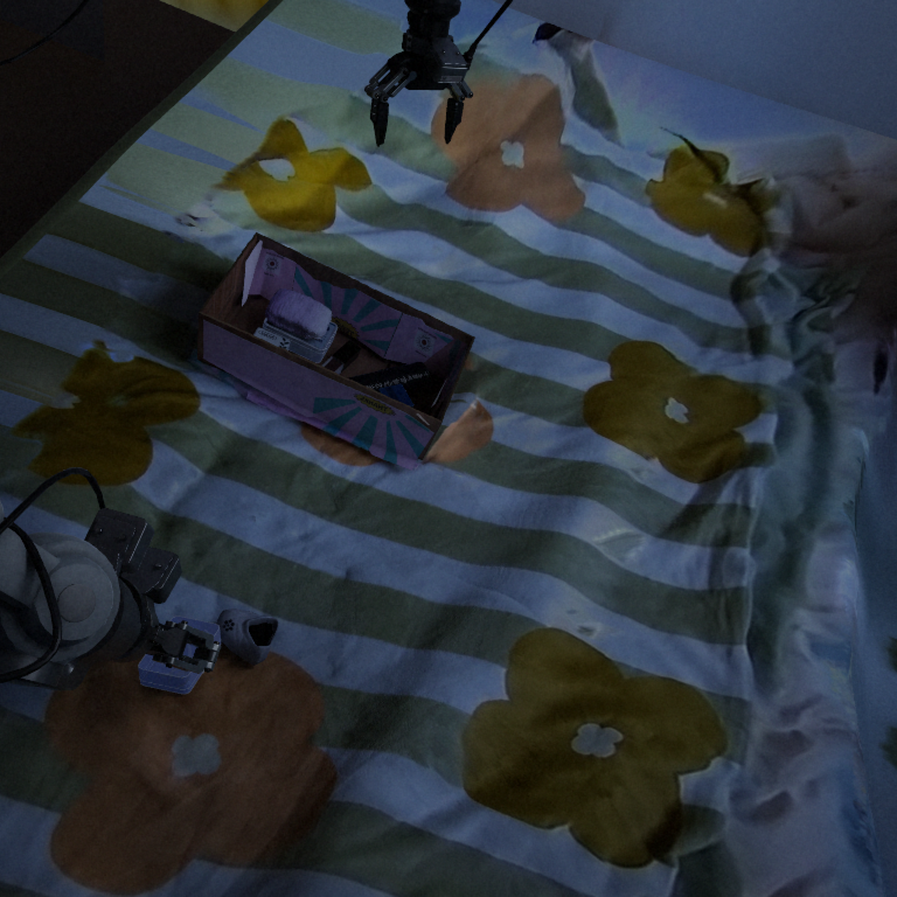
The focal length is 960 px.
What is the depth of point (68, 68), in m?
2.361
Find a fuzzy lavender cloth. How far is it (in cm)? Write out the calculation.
Location: (280, 306)
Endpoints: (269, 301), (328, 326)
Span in the image = sqrt((328 - 269)**2 + (326 - 301)**2) = 64 px
Physical span ~ 8.0 cm
Depth = focal length * physical span / span in the image = 960 * 8.0 / 64 = 120.0 cm
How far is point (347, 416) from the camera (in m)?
1.226
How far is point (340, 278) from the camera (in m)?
1.294
